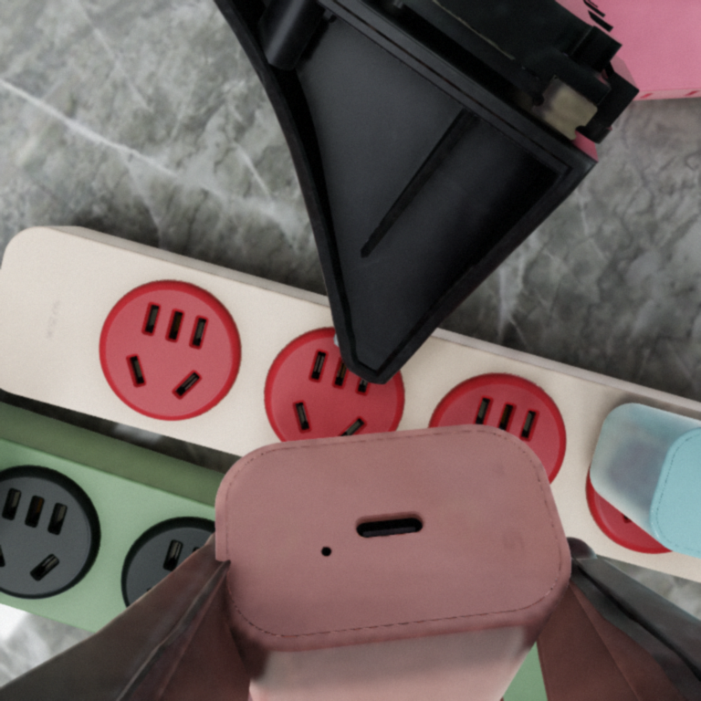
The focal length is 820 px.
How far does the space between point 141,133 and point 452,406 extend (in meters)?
0.12

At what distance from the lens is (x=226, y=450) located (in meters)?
0.22

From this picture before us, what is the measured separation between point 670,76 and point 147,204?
0.492ft

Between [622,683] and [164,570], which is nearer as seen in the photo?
[622,683]

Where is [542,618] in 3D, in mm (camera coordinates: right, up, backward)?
(22, -31, -95)

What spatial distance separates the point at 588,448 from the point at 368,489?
5.17 inches

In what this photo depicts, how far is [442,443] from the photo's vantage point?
10.8 centimetres

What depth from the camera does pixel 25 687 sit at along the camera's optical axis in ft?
0.21

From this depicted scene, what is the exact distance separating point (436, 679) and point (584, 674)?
2.2 centimetres

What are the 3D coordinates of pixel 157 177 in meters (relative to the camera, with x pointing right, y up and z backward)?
(-0.056, 0.051, -0.238)

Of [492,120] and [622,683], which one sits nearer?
[622,683]

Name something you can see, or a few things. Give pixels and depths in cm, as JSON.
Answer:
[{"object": "salmon pink plug", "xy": [419, 572], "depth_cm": 9.6}]

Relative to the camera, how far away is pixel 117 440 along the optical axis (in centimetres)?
24.6

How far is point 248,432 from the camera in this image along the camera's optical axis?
0.716ft

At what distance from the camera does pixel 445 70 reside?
0.480 feet

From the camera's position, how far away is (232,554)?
0.10 meters

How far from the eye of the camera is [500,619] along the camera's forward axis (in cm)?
9.3

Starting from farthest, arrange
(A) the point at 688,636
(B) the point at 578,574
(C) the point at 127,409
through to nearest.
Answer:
(C) the point at 127,409 → (B) the point at 578,574 → (A) the point at 688,636
